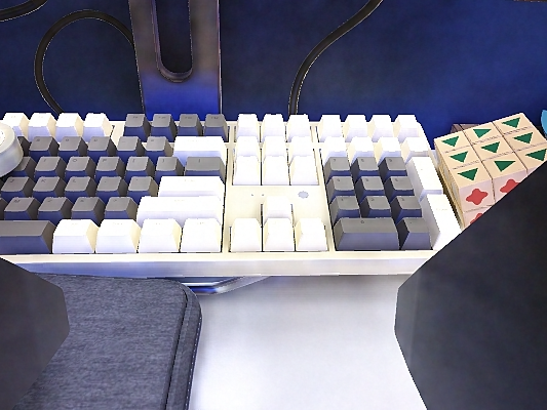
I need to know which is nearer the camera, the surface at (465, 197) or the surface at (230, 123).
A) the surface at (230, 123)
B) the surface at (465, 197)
B

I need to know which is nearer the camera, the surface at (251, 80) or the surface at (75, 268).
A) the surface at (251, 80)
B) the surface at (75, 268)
B

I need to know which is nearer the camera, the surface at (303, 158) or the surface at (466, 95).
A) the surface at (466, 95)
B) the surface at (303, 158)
B

